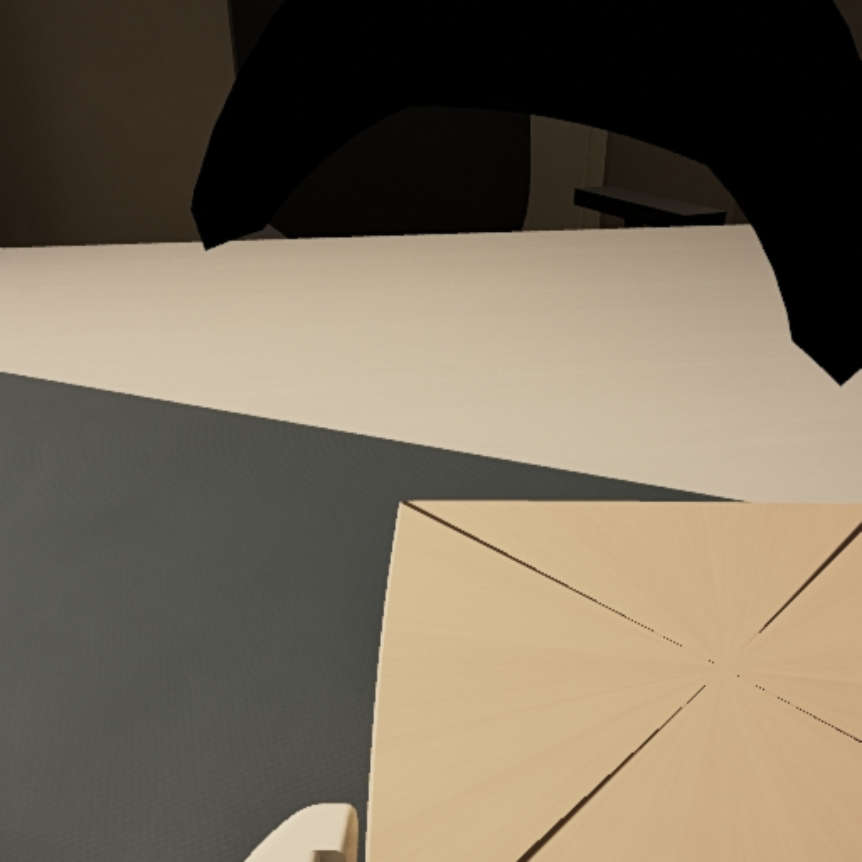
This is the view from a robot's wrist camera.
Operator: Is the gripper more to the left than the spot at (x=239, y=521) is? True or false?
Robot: False.
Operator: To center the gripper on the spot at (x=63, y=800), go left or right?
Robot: Left, that's it.
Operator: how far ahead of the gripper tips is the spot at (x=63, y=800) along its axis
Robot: Close to 2.6 centimeters.
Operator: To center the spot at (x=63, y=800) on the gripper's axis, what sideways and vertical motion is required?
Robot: You'd move 5.7 centimeters to the left and 2.1 centimeters down.
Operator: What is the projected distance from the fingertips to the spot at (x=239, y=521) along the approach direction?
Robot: Something like 9.5 centimeters.
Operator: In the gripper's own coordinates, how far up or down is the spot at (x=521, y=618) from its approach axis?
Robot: For the arm to point straight at the spot at (x=521, y=618), its up/down shift in the gripper frame is 1.1 centimeters up.
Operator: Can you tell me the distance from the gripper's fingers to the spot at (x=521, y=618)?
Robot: The spot at (x=521, y=618) is 1.9 centimeters away.
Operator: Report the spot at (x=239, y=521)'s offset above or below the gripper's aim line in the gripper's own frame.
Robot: The TCP, moving up or down in the gripper frame to center on the spot at (x=239, y=521), needs to go 1.1 centimeters down.
